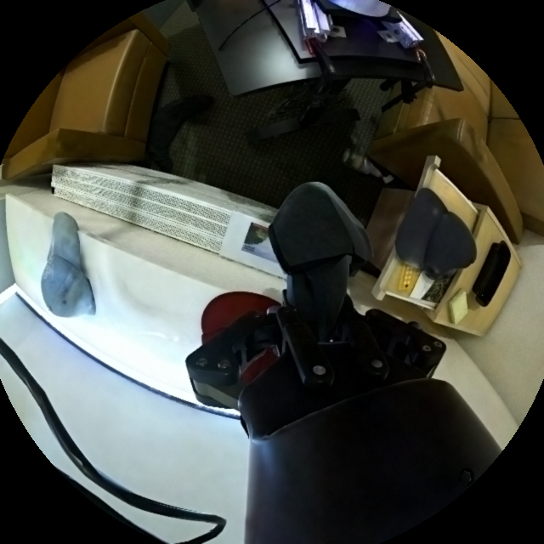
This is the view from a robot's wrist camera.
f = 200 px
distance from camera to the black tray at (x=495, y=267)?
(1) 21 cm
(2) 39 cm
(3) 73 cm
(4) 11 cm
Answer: 2
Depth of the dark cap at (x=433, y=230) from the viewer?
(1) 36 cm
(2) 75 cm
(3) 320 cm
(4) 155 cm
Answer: 1
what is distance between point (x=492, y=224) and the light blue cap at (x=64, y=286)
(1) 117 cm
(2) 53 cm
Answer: 1
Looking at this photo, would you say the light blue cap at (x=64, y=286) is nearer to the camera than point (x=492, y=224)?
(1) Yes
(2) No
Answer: 1
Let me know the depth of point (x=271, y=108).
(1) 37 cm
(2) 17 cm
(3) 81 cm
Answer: 3
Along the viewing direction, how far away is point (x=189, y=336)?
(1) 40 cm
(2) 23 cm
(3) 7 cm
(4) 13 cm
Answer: 1
